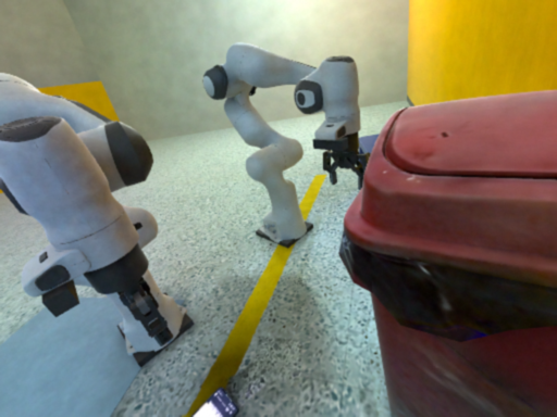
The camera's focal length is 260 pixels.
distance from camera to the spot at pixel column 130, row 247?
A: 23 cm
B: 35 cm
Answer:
B: 35 cm
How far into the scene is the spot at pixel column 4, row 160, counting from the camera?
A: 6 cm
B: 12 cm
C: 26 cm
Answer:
C: 26 cm
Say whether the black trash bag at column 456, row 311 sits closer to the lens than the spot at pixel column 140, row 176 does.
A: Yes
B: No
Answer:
A: Yes
